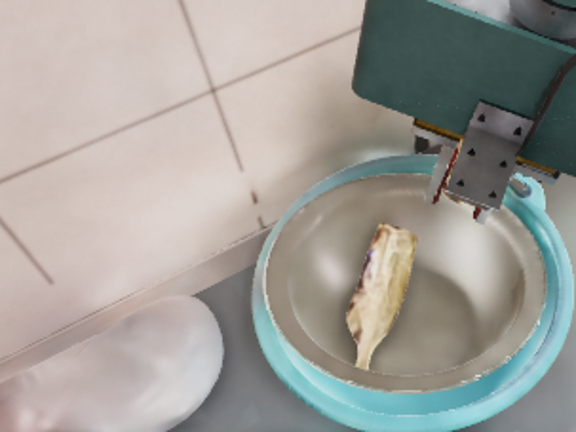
**Ignore everything else; how wide is the food at pixel <375, 297>, in inches?**
1.4 inches

**Depth reading at the food at pixel <375, 297>, in inches?**
20.5 inches

**Actual length of the food at pixel <375, 297>, please. (Unit: inches)**
4.1 inches

